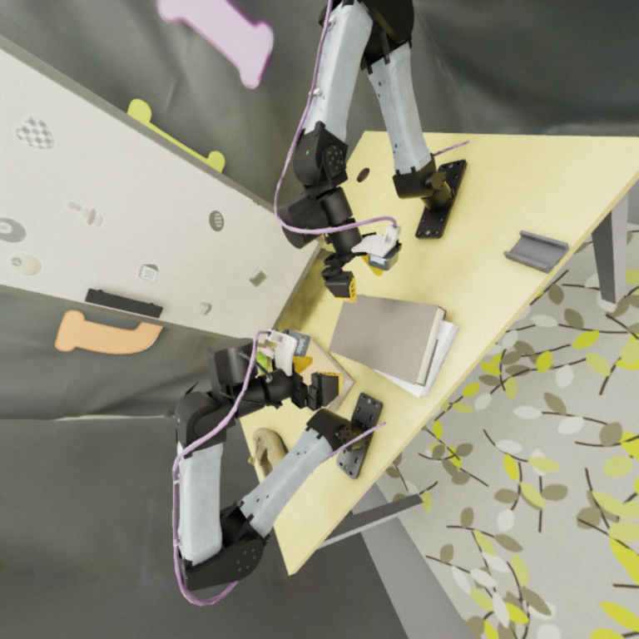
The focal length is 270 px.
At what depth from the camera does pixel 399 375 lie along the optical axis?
1.830 feet

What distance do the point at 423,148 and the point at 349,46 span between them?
0.229 m

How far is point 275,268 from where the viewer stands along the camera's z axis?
768 millimetres

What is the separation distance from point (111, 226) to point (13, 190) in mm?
135

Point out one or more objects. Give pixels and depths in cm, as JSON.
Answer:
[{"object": "grey-brown book", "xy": [383, 339], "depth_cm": 61.0}, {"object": "dark grey cradle", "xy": [529, 249], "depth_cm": 50.5}, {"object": "white book", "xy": [447, 329], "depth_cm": 55.2}]

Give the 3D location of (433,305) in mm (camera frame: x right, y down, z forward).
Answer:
(231, -28, 542)

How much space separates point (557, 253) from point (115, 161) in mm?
819

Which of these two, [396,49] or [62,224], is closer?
[396,49]

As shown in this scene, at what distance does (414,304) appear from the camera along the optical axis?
574mm

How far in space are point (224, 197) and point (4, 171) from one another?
1.146 ft

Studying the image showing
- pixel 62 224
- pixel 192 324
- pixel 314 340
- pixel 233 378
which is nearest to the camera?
pixel 233 378

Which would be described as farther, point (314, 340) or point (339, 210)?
point (314, 340)

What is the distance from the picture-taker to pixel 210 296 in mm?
714

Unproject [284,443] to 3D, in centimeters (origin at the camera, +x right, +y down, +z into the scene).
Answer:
(-11.6, 40.4, 87.9)

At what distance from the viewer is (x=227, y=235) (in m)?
0.662

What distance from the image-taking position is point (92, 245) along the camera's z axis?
544 millimetres

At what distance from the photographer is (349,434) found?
1.920ft

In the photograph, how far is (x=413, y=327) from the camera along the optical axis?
563mm
